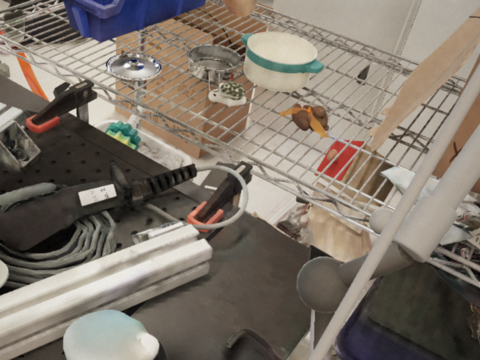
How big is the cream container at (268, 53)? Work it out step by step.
Real span ≈ 13.1 cm
Edge pixels: (244, 61), (320, 61)
Apparent span = 320 - 244 = 76 px
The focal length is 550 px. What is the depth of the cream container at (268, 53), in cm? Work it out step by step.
Distance from the camera = focal length × real span / apparent span = 550 × 13.1 / 76 = 94.8 cm
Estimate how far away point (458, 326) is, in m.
1.06
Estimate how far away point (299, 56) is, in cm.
101.8
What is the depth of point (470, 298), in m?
0.86
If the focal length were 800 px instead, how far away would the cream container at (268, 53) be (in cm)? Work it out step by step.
Distance from the camera = focal length × real span / apparent span = 800 × 13.1 / 76 = 137.9 cm
